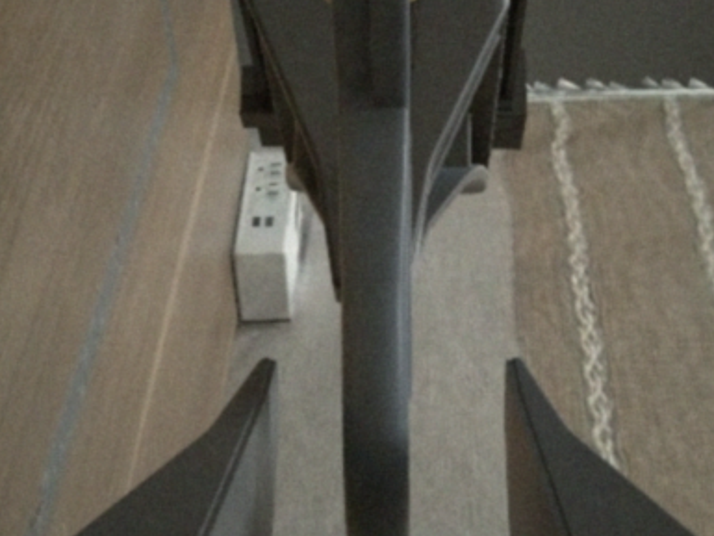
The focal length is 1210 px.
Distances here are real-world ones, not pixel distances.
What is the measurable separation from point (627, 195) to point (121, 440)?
22.22 inches

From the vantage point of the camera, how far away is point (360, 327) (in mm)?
191

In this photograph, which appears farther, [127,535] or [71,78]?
[71,78]

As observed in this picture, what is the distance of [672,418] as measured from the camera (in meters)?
0.85

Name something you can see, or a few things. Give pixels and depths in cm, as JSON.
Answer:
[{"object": "scissors", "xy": [368, 93], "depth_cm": 19.3}, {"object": "white box", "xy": [258, 204], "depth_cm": 98.5}]

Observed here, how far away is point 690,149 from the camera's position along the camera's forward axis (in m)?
1.07

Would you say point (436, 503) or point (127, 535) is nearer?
point (127, 535)

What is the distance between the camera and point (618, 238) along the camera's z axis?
99.4cm

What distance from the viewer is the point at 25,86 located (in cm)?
48.2

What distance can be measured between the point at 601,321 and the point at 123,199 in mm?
427

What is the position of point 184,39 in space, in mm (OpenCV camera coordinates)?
(-112, -148, 789)

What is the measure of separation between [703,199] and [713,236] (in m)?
0.05

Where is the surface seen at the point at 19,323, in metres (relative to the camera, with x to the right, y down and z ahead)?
(-0.129, 0.021, 0.472)

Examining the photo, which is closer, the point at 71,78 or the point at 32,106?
the point at 32,106

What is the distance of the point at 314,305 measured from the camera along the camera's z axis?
997mm

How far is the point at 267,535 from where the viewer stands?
0.653ft

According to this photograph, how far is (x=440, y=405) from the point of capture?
34.46 inches

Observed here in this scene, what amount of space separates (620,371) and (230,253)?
30.8 centimetres
